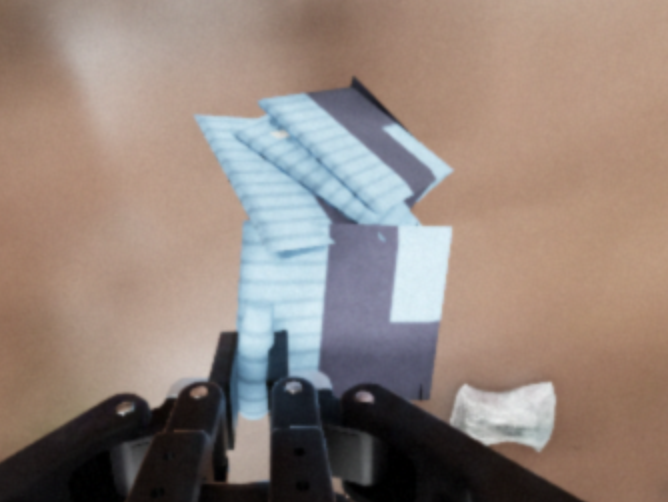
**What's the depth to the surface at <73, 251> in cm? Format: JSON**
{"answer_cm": 42.7}

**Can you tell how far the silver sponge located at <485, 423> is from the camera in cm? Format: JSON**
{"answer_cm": 54.5}

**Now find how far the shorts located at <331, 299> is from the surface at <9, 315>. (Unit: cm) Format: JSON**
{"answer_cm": 47.5}

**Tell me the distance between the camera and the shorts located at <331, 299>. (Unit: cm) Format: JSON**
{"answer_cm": 16.3}

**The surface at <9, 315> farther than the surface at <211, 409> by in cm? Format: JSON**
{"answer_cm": 33.2}

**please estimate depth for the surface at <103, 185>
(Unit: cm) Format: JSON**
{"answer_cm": 41.4}

